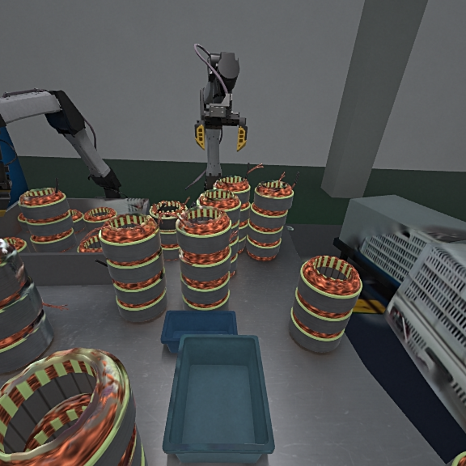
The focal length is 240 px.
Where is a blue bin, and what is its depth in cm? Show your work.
Location: (197, 417)
Endpoints: (170, 398), (267, 399)
Span in the image = √((267 − 170)² + (399 − 398)²) = 97 px
Physical span ≈ 14.0 cm
Distance from the camera = focal length × physical span / span in the image = 240 × 14.0 / 97 = 34.6 cm
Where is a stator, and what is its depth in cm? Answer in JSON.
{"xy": [90, 434], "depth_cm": 17.1}
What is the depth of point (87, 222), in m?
0.833
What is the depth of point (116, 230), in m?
0.435
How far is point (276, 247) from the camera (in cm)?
74.6
